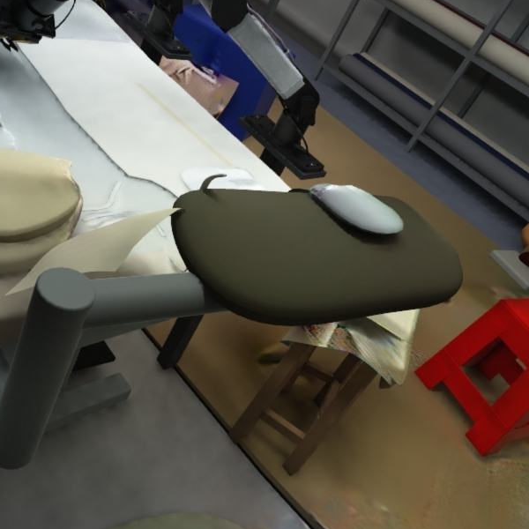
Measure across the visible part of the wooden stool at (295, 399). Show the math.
Physical span ≈ 18.8 cm
Opposite edges: (267, 379), (334, 427)
Span in pixels = √((334 − 267)² + (427 − 379)²) = 82 px
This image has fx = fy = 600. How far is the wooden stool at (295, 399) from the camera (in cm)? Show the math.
Depth = focal length × physical span ÷ span in pixels = 600 × 18.8 ÷ 82 = 137.6 cm
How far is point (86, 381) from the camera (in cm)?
151.8
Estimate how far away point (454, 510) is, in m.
1.602
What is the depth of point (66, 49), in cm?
121.5
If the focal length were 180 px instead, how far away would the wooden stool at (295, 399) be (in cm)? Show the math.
Depth = focal length × physical span ÷ span in pixels = 180 × 18.8 ÷ 82 = 41.3 cm
